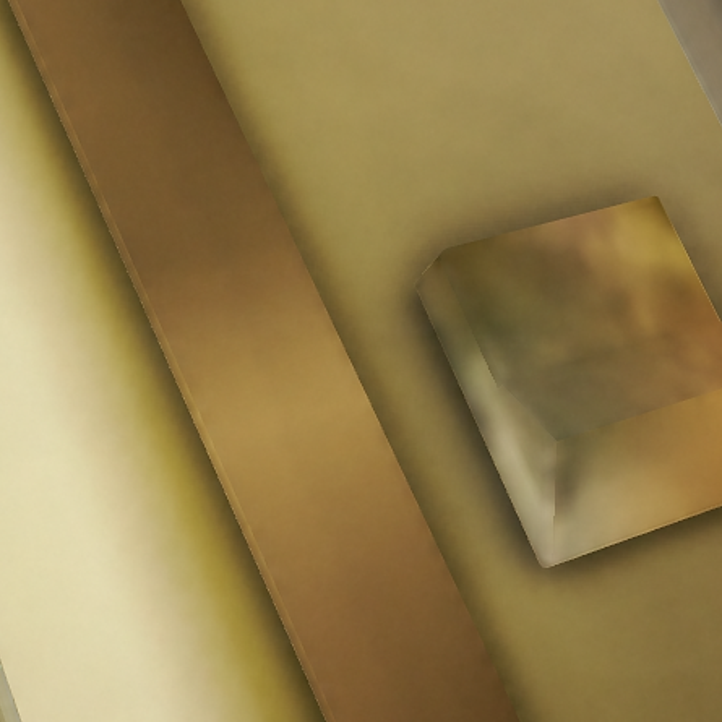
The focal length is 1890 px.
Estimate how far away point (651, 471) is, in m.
0.324
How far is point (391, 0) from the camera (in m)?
0.365
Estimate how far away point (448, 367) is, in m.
0.334
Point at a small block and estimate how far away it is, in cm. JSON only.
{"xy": [625, 352], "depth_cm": 33.1}
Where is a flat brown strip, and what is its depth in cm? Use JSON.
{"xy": [195, 206], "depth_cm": 32.5}
